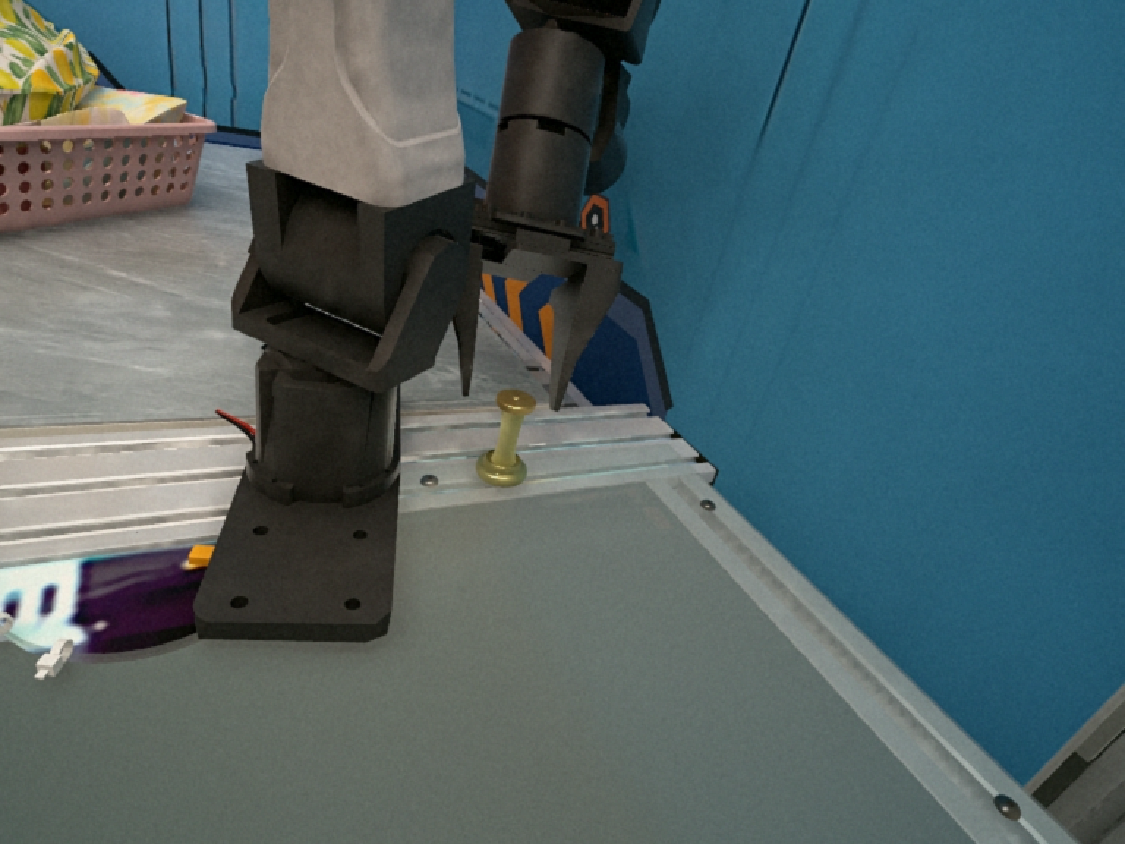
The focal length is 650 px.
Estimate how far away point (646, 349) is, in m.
0.493
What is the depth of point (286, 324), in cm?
29.0
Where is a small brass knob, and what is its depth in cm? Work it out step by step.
Position in the image: (504, 471)
Edge pixels: (496, 486), (525, 392)
Apparent size = √((525 - 496)² + (486 - 392)²) = 98 px
Real size ≈ 5.3 cm
Distance from the camera = focal length · real size / apparent size = 650 · 5.3 / 98 = 35.2 cm
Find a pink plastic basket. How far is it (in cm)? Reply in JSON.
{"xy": [169, 132], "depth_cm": 57.2}
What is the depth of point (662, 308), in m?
0.474
